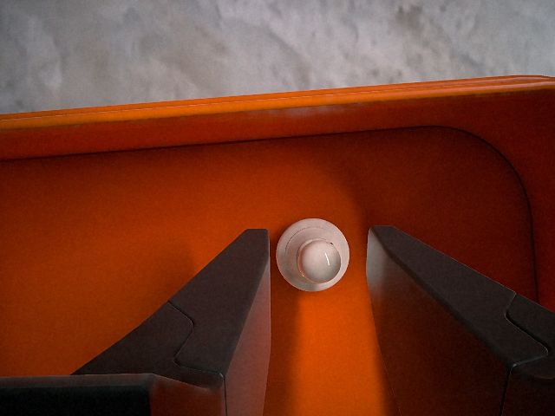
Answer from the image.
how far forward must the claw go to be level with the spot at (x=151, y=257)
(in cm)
approx. 2.1 cm

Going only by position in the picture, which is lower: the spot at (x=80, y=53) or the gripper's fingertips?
the gripper's fingertips

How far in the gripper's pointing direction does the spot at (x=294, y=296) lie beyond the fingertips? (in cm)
approx. 1.7 cm

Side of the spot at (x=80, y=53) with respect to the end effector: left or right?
left

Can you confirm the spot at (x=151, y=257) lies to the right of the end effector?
no

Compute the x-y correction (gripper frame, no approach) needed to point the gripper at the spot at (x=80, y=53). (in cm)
left by 5.2 cm and up by 2.9 cm

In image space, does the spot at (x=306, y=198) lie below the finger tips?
no

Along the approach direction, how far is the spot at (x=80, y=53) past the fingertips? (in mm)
approx. 45 mm

